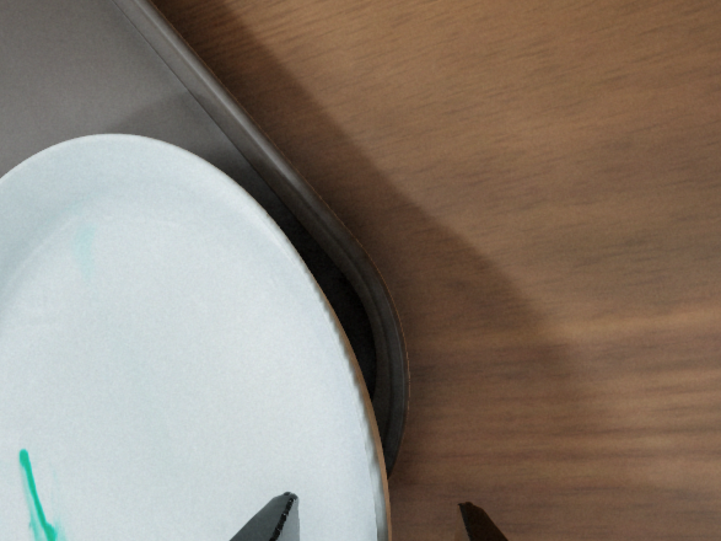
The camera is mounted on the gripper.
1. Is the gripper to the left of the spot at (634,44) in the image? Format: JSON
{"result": true}
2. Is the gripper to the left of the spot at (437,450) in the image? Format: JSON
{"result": true}
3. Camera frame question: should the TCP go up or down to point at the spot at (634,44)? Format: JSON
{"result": "up"}
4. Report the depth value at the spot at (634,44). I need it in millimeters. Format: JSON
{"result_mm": 109}
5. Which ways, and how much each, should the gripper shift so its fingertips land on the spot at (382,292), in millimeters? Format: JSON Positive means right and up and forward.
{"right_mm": 0, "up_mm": 36, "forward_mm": 29}
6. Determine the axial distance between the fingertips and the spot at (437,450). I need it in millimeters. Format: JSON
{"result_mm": 34}
